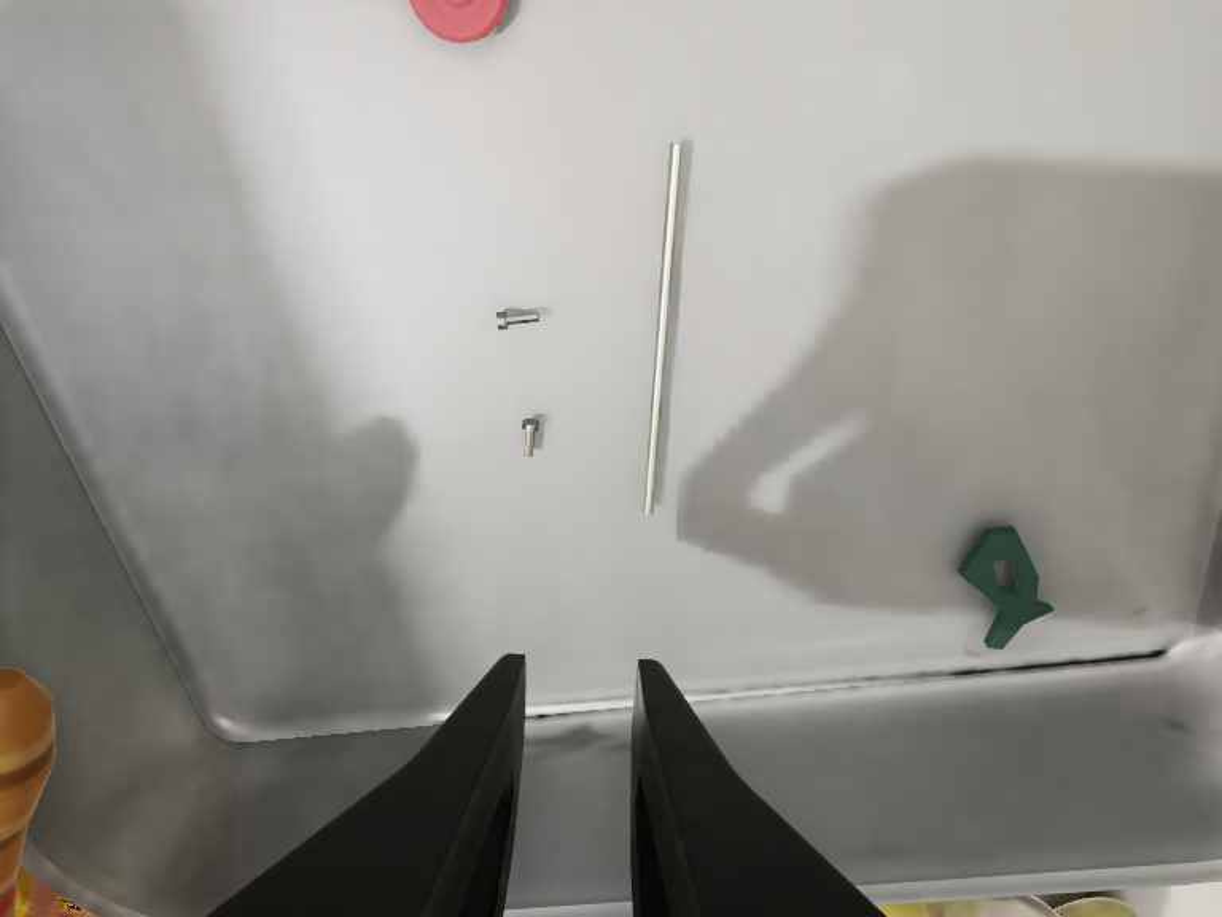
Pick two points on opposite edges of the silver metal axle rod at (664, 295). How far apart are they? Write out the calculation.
Actual span: about 6.1 cm
Edges: (648, 514), (676, 143)
Span in the image = sqrt((676 - 648)^2 + (514 - 143)^2) = 372 px
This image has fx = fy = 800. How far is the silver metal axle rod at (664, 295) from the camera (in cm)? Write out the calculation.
Distance = focal length * actual span / span in the image = 800 * 6.1 / 372 = 13.1 cm
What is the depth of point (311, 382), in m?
0.136
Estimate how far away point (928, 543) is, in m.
0.147
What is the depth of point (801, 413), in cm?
13.6
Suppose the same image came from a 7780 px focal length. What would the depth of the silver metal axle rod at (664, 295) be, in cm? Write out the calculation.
Distance = focal length * actual span / span in the image = 7780 * 6.1 / 372 = 127.6 cm
